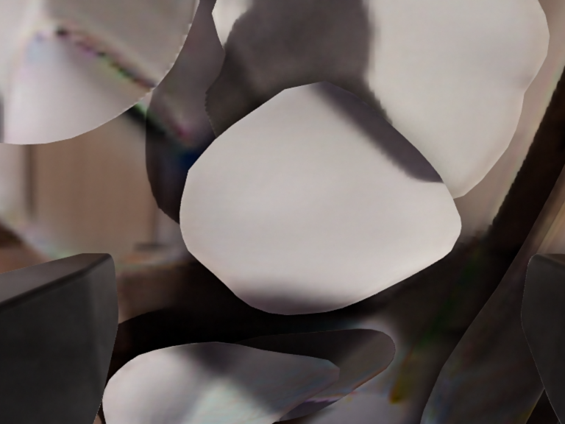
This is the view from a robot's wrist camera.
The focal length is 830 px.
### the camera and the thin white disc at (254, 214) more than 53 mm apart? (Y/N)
Y.

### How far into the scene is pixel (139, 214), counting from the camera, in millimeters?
133 mm.

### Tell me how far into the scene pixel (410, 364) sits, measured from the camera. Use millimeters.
166 mm.

